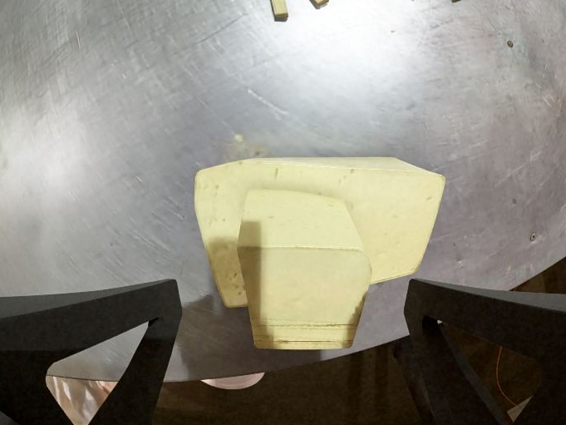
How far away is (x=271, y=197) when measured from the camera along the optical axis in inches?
6.12

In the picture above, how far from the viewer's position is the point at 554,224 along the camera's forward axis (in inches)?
8.83

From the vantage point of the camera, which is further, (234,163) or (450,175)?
(450,175)

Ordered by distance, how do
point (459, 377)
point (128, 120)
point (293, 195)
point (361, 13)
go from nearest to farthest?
point (459, 377), point (293, 195), point (361, 13), point (128, 120)

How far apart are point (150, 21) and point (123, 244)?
0.673 ft

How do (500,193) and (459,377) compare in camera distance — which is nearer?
(459,377)

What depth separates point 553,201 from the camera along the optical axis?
0.713 feet

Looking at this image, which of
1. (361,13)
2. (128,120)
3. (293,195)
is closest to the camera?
(293,195)

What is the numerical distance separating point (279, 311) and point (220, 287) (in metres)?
0.081

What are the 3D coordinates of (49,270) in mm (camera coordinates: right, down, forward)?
(-286, 74, 261)

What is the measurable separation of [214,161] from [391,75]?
15.7cm

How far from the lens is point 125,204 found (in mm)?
230

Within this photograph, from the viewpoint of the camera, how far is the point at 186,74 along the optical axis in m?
0.200

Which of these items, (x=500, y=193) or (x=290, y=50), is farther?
(x=500, y=193)

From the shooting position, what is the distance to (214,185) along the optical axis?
0.555ft

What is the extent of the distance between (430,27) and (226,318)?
323 mm

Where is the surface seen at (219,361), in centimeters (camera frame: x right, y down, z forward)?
(-6.9, 16.2, 27.5)

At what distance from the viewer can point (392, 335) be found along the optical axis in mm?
260

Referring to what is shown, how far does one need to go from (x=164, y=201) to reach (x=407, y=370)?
2.164 ft

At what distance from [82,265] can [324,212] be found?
0.881ft

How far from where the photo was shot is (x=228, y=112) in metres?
0.208

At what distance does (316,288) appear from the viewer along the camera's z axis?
4.77 inches

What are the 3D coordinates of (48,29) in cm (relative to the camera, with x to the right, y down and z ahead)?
(-25.2, -19.0, 18.2)
